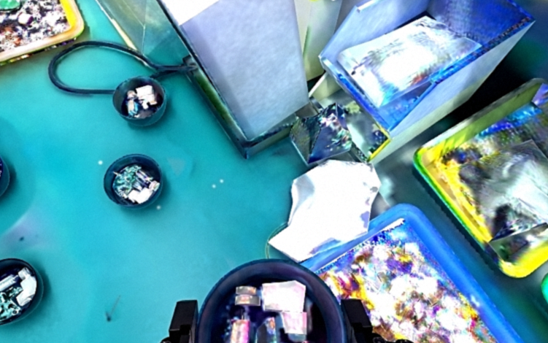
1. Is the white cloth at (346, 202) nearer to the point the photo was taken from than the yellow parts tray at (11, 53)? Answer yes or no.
Yes
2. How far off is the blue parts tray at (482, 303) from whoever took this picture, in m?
Approx. 0.408 m
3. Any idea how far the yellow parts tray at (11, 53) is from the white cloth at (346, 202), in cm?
Approx. 44.7 cm
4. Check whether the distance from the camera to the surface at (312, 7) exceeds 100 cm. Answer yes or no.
No
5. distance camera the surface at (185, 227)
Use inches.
Approx. 17.7 in
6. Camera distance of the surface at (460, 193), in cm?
Approx. 47.8 cm
